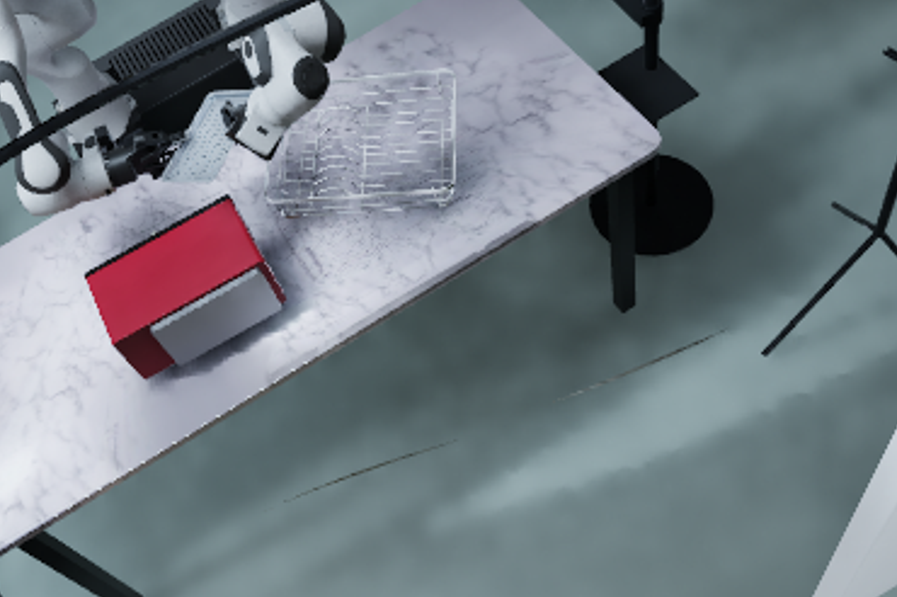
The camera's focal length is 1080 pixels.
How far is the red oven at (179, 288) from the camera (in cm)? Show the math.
True span ≈ 32.0 cm
Opposite edges: (107, 327), (257, 247)
Span in the image = sqrt((257 - 107)^2 + (327 - 247)^2) = 170 px
Distance from the camera = focal length * true span / span in the image = 1080 * 32.0 / 170 = 203.3 cm
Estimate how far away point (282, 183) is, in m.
2.353
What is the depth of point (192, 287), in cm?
203.3
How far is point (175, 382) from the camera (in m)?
2.149
